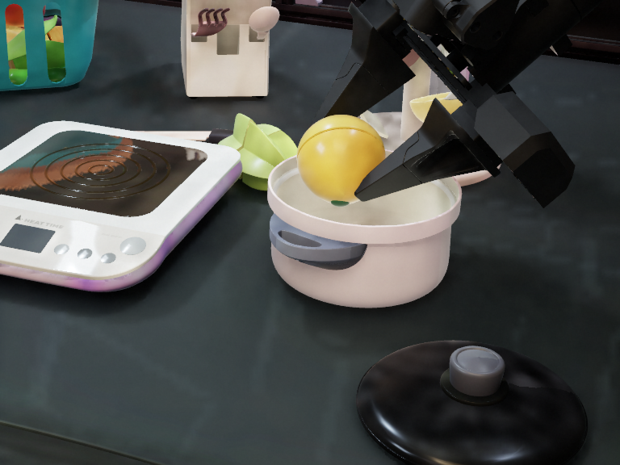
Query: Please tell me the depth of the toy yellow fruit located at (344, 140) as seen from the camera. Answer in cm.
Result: 58.6
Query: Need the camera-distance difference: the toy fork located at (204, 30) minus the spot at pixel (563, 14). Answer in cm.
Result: 28.6
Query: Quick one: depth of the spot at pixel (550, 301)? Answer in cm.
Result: 62.5
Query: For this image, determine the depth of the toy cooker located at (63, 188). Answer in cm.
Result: 65.7
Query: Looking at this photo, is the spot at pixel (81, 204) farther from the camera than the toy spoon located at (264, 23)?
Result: Nope.
